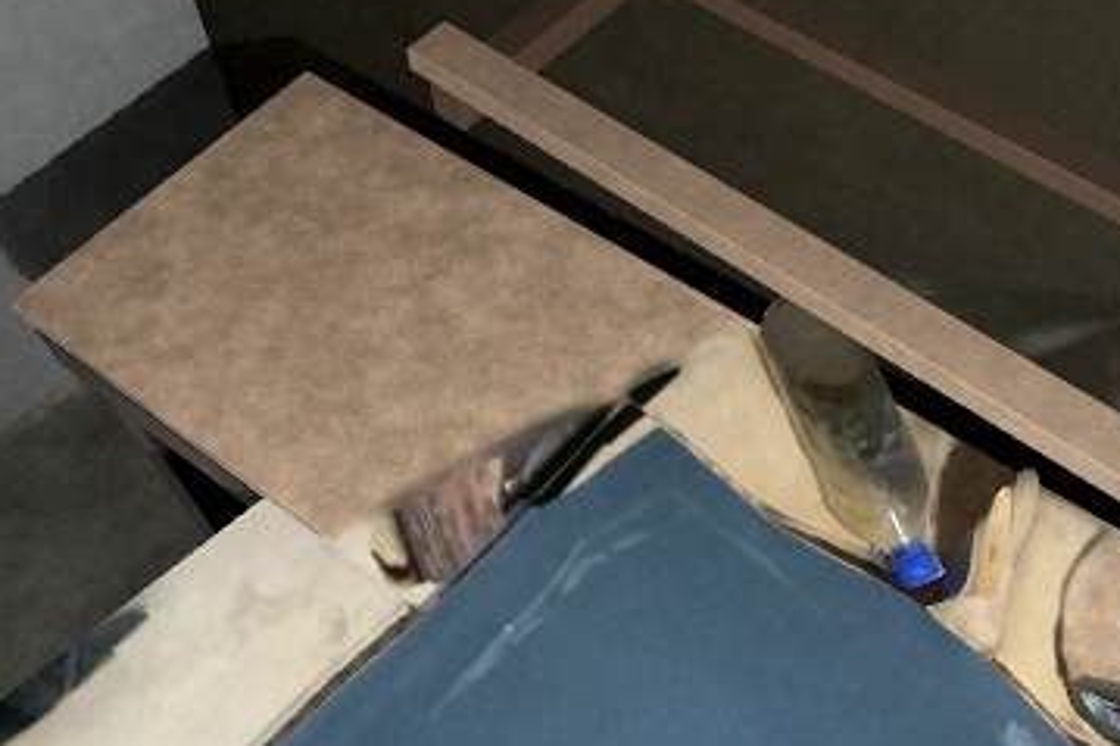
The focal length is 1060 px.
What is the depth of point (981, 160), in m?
0.786
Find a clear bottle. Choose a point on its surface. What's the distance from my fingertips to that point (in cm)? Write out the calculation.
Where the fingertips would meet: pixel (552, 504), depth ~ 7.0 cm
Clear bottle: pixel (837, 426), depth ~ 81.4 cm
Forward = object depth - fingertip depth = 81.4 - 7.0 = 74.4 cm
Right of the fingertips ~ 19.1 cm
Down from the fingertips ~ 0.7 cm
Total distance = sqrt(forward**2 + right**2 + down**2) = sqrt(74.4**2 + 19.1**2 + 0.7**2) = 76.8 cm
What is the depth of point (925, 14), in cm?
72.9
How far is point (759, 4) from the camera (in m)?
0.774
